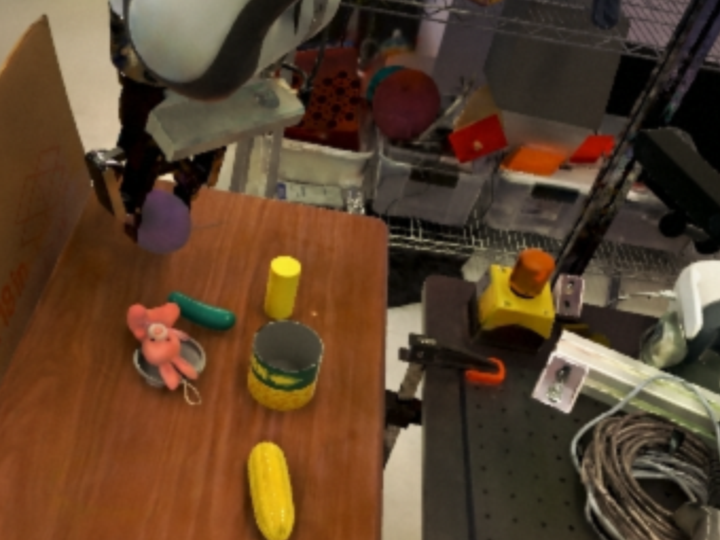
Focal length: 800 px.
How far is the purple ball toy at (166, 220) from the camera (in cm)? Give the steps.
True span ≈ 6.1 cm
Edges: (158, 253), (173, 193)
Span in pixels = sqrt((173 - 158)^2 + (253 - 193)^2) = 62 px
Depth = focal length * true span / span in pixels = 800 * 6.1 / 62 = 78.7 cm
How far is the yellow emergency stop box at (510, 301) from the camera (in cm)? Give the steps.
True span ≈ 9.2 cm
Edges: (468, 301), (552, 301)
Span in pixels = 552 - 468 = 84 px
Depth = focal length * true span / span in pixels = 800 * 9.2 / 84 = 87.6 cm
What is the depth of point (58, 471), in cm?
65.5
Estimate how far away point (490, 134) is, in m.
1.979
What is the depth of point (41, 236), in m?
0.847
